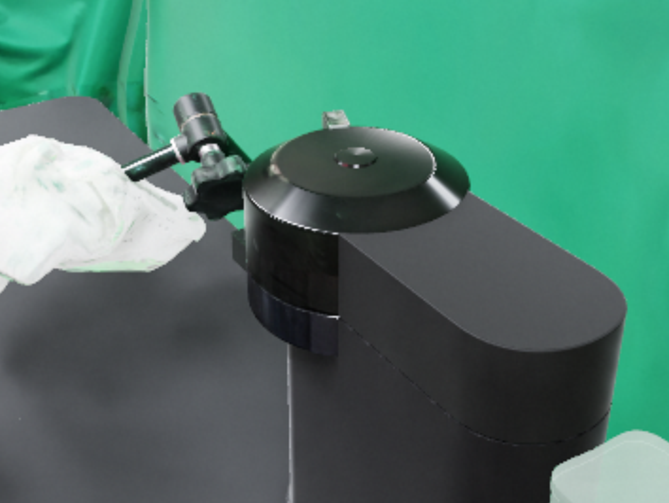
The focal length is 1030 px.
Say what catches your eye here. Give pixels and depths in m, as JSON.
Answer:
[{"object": "white cloth", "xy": [61, 201], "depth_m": 0.891}]

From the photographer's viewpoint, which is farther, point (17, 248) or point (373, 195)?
point (17, 248)

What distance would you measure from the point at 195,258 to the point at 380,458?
53.6 cm

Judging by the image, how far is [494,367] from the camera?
0.537m

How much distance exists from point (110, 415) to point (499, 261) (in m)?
0.463

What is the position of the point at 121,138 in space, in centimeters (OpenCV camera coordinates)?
(-29.8, -15.7, 141.3)

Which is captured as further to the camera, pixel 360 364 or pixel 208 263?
pixel 208 263

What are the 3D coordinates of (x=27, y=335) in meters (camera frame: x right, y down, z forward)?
(-0.310, 0.086, 1.022)

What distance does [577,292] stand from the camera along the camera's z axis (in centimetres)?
57.1

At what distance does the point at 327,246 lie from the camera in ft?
2.059

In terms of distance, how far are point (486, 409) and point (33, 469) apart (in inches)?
18.36

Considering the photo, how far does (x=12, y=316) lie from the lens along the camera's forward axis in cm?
104.9

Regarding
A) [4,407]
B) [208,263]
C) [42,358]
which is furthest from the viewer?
[208,263]

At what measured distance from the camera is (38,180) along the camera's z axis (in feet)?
2.892

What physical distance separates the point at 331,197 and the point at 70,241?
13.66 inches

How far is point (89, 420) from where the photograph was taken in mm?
916

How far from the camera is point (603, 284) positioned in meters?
0.577

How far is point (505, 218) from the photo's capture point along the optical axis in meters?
0.638
